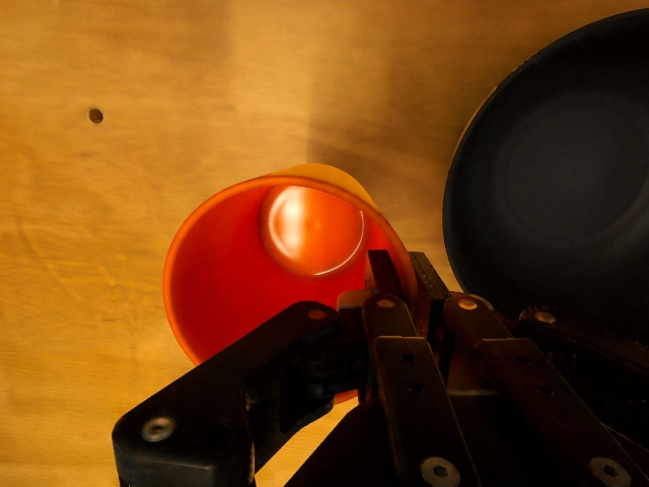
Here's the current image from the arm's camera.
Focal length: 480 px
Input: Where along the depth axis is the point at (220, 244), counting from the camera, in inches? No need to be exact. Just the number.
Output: 7
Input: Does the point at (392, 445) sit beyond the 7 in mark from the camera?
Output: Nope.
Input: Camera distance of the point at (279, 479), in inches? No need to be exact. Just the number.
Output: 16
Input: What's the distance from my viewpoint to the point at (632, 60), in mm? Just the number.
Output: 245
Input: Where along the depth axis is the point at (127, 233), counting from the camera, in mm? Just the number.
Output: 328
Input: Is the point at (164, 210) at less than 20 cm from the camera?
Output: Nope.
